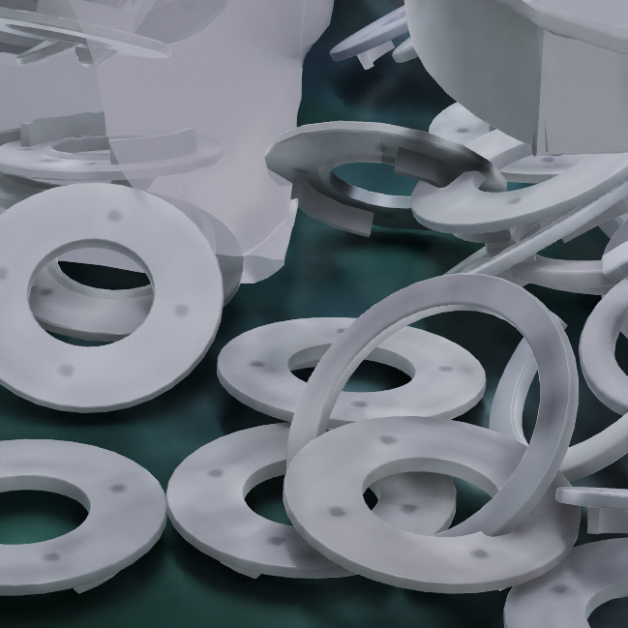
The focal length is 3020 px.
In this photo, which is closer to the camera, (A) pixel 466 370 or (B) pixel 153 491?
(B) pixel 153 491

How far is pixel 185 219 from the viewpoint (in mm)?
532

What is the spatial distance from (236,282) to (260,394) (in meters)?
0.045

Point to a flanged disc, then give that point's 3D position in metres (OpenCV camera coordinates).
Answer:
[392,553], at (0.012, 0.036, 0.449)

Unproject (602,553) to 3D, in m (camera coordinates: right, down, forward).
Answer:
(0.044, 0.037, 0.460)

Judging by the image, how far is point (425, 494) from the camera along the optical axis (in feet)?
1.566

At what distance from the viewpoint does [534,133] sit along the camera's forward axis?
0.858ft

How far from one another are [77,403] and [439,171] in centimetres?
8.3

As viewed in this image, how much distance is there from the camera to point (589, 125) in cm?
26.0

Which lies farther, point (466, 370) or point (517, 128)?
point (466, 370)

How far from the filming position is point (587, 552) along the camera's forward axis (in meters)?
0.460

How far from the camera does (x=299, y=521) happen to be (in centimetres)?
45.4

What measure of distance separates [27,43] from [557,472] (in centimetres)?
21.6

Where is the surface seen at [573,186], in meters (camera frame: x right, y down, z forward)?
(0.045, -0.022, 0.528)

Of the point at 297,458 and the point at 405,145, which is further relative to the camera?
the point at 405,145

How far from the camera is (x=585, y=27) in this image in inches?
10.03

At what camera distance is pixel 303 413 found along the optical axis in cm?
48.6

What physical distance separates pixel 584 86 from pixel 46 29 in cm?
34.5
